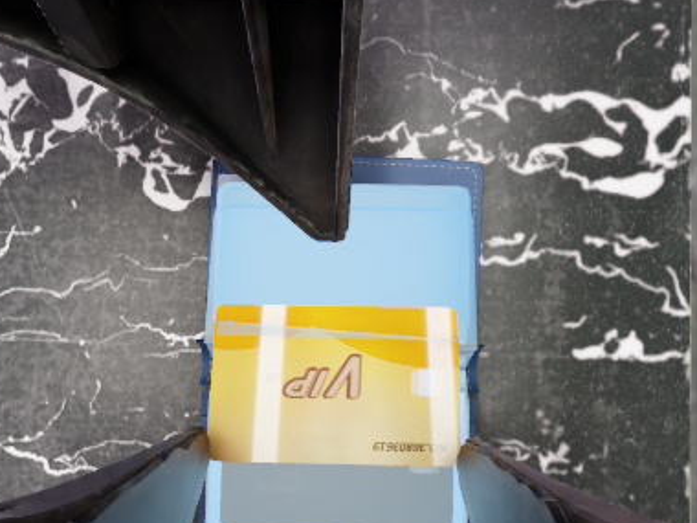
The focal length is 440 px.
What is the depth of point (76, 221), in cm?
17.5
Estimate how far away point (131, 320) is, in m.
0.174
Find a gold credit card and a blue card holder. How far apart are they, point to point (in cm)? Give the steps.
Gold credit card: at (281, 395), depth ≈ 15.0 cm
Blue card holder: at (409, 259), depth ≈ 15.8 cm
Difference across the image ≈ 6.6 cm
Depth difference = 15.8 − 15.0 = 0.8 cm
Straight-line distance = √(difference across the image² + depth difference²) = √(6.6² + 0.8²) = 6.6 cm
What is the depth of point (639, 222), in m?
0.171
